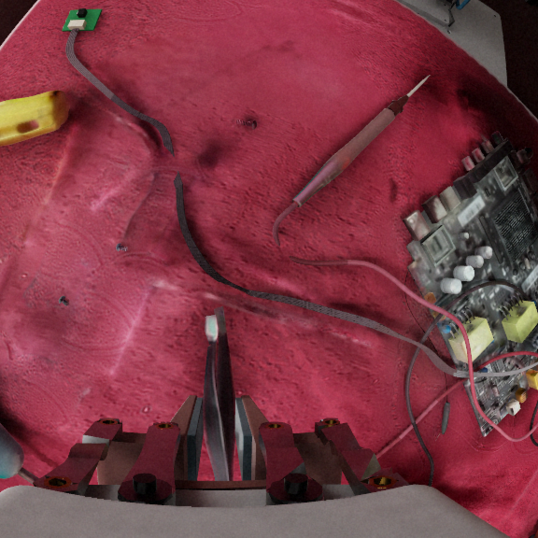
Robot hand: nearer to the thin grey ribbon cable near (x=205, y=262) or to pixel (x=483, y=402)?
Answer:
the thin grey ribbon cable near (x=205, y=262)
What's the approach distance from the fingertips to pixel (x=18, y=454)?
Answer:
about 1.8cm
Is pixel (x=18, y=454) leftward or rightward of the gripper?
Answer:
left
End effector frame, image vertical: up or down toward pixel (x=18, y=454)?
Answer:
down
